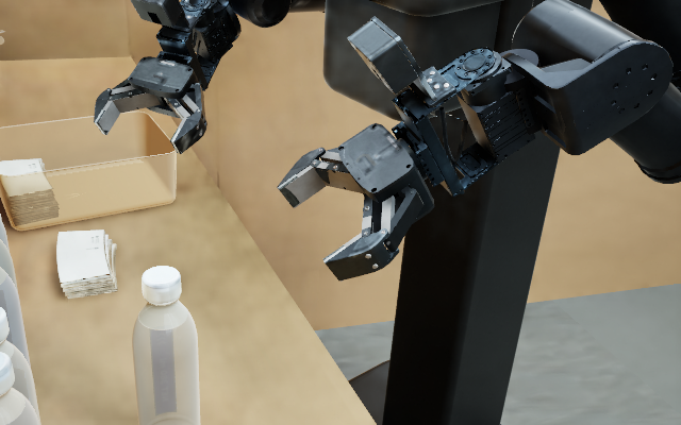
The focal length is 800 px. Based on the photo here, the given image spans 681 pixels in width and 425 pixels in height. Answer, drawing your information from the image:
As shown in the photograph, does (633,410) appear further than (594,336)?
No

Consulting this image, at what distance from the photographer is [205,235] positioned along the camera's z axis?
3.678 ft

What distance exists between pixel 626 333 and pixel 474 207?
1.399 m

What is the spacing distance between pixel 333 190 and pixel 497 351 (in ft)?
2.619

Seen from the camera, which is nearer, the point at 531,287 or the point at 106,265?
the point at 106,265

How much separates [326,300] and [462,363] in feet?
3.116

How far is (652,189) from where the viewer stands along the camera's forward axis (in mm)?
2365

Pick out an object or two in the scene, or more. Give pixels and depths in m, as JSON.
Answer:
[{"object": "water bottle", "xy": [178, 392], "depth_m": 0.706}]

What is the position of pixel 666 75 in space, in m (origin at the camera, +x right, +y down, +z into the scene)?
(0.263, -0.110, 0.647)

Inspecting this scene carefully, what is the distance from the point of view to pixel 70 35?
1683 millimetres

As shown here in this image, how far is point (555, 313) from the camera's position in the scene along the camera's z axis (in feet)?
7.910

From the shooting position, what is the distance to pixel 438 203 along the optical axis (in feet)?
3.987

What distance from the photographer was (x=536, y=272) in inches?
94.42

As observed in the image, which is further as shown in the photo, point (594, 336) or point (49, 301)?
point (594, 336)

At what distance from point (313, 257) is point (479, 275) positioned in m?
0.962

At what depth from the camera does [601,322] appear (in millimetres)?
2388

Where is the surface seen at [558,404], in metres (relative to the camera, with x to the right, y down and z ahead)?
(0.561, 0.495, 2.066)

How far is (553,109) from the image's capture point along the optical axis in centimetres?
64.8
